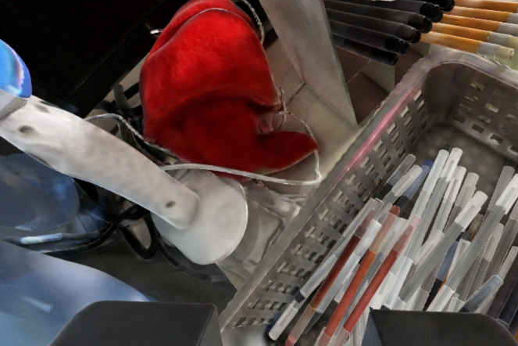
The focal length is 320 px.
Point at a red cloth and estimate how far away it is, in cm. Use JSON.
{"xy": [219, 64], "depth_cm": 25.9}
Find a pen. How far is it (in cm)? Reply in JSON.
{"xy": [411, 261], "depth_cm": 24.4}
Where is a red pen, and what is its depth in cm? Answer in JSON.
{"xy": [386, 228], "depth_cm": 24.6}
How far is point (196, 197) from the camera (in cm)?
25.4
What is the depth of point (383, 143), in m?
0.247
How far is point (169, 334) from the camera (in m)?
0.042
